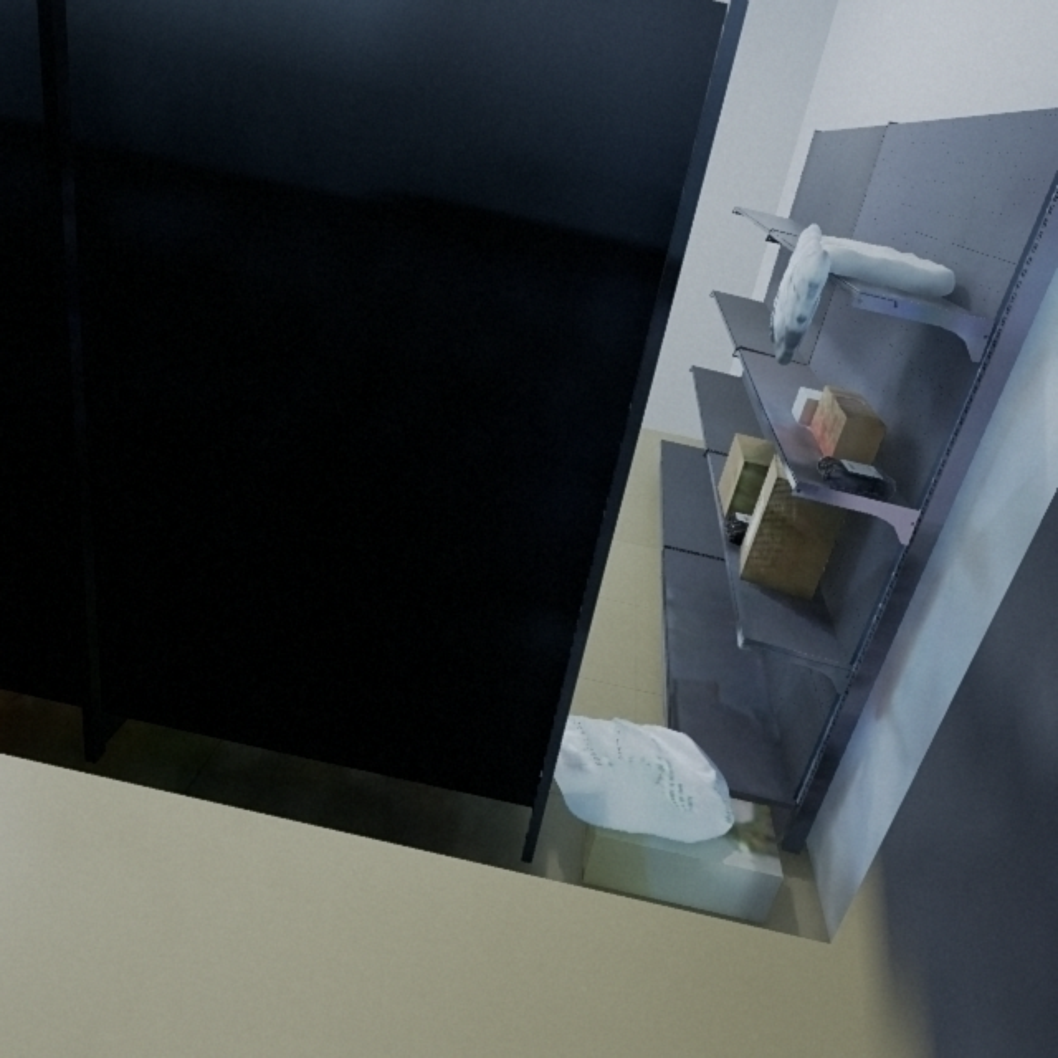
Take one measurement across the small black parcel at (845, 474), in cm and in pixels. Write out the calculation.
Physical size ≈ 18.6 cm
Endpoints: (816, 467), (895, 487)
Size in pixels = √((895 − 816)² + (487 − 467)²) = 81 px
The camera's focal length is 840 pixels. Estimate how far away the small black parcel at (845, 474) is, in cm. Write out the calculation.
Distance from the camera = focal length × physical size / size in pixels = 840 × 18.6 / 81 = 192.9 cm
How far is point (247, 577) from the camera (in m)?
1.983
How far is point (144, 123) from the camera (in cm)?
159.3
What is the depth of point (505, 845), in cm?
224.2
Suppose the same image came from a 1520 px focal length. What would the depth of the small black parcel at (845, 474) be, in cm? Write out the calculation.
Distance from the camera = focal length × physical size / size in pixels = 1520 × 18.6 / 81 = 349.0 cm
